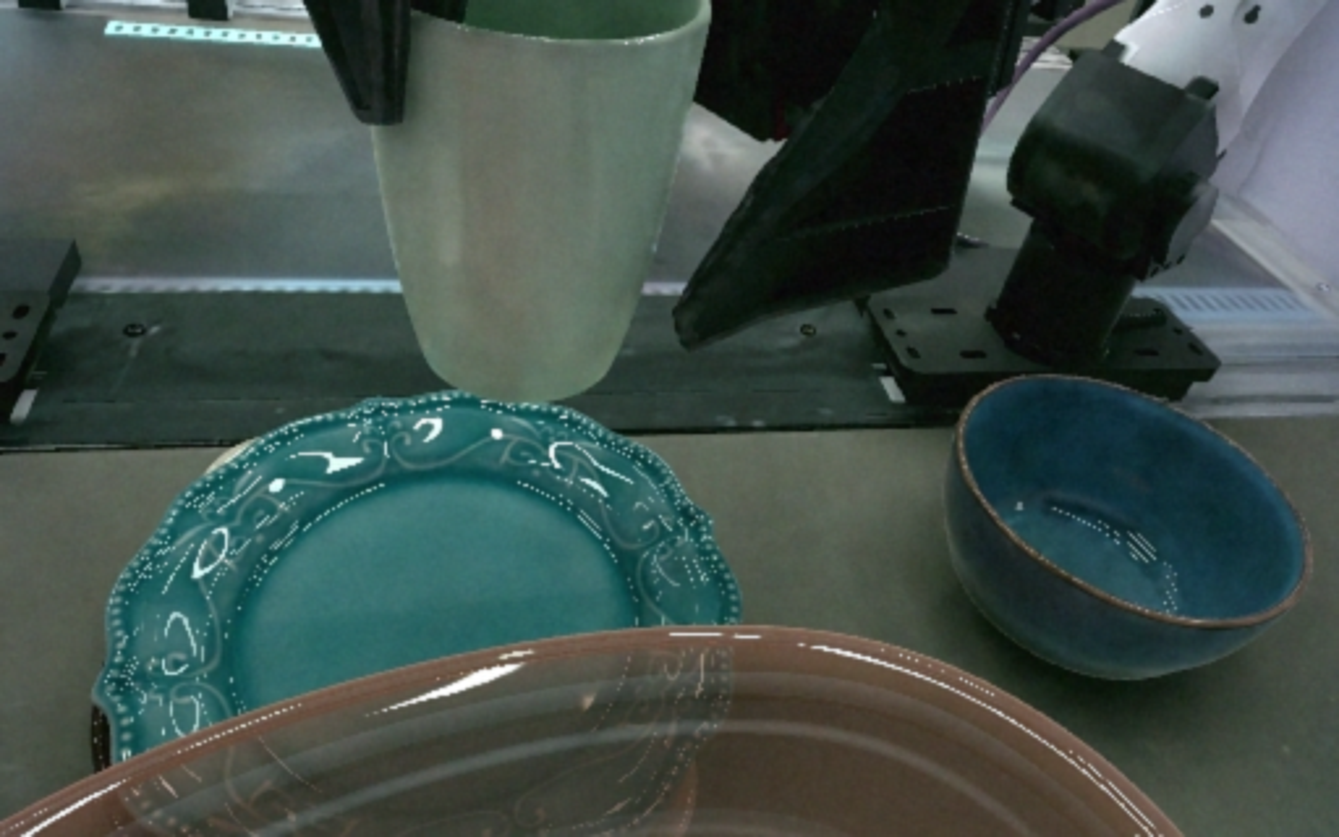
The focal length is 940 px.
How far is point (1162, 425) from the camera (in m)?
0.431
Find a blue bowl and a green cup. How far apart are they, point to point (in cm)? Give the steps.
Blue bowl: pixel (1107, 479), depth ~ 44.9 cm
Green cup: pixel (500, 202), depth ~ 20.5 cm
Offset in the image plane ~ 25.7 cm
Depth offset = 44.9 - 20.5 = 24.4 cm
Straight-line distance = sqrt(offset in the image plane**2 + depth offset**2) = sqrt(25.7**2 + 24.4**2) = 35.4 cm
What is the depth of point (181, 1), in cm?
79.9
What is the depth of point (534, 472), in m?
0.382
